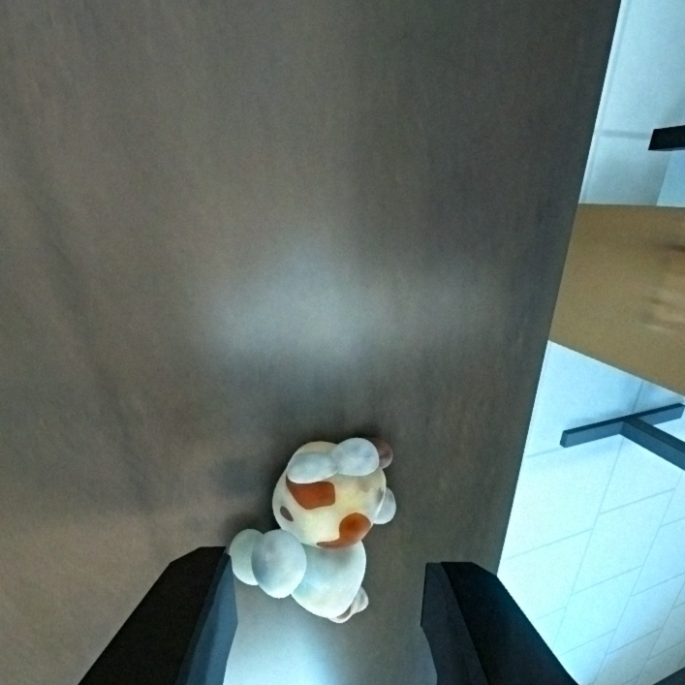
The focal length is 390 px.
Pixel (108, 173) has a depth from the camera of 9 centimeters.
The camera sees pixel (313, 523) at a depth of 11 centimeters.
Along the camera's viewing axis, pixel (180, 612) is 8 centimeters out.
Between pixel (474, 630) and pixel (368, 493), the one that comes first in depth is pixel (474, 630).
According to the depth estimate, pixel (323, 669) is 18 centimeters from the camera.
